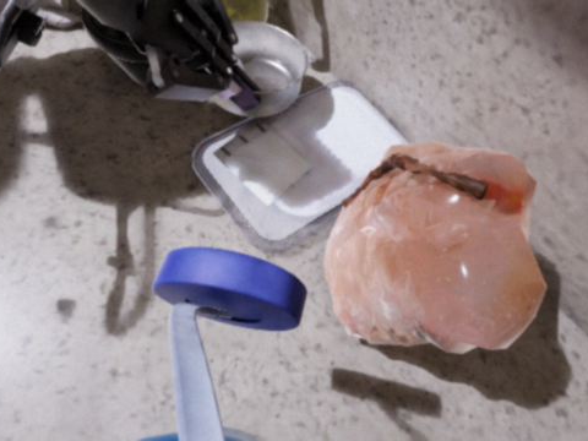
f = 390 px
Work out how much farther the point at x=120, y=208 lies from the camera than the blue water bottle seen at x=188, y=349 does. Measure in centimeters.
26.2 cm.

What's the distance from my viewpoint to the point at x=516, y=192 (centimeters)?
23.0 cm.

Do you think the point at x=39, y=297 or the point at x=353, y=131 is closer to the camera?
The point at x=39, y=297.

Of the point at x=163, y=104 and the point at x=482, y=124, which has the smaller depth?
The point at x=482, y=124.

